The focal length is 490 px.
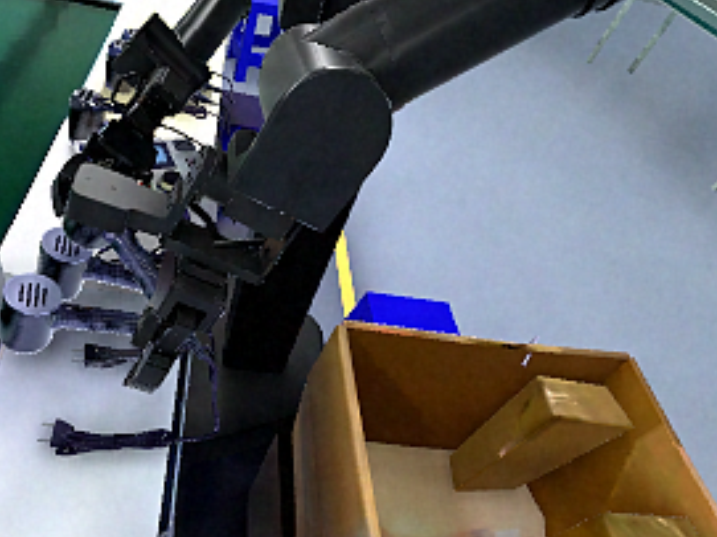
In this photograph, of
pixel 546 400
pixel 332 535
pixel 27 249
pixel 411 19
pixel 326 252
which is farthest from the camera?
pixel 326 252

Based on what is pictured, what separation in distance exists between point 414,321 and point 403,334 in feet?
1.80

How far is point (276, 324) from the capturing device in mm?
1113

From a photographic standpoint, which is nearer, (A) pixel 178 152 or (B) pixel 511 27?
(B) pixel 511 27

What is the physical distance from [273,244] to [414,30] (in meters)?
0.20

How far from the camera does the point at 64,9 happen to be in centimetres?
135.9

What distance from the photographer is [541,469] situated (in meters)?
1.02

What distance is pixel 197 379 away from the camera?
115.4 centimetres

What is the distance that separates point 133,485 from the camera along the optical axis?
527mm

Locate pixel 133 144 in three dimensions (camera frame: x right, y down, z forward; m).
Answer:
(-0.327, -0.170, 0.654)

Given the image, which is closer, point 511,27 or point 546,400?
point 511,27

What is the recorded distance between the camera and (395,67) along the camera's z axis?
33.7 centimetres

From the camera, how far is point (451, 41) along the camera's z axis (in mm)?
337

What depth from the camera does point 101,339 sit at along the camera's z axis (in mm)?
648

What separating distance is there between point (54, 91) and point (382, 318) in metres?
0.97

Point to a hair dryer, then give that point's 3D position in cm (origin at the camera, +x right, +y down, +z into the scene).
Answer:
(33, 331), at (-42.5, 8.4, 54.8)

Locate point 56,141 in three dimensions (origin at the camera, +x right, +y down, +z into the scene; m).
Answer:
(-0.633, -0.257, 0.924)

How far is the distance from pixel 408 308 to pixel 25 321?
3.284 ft
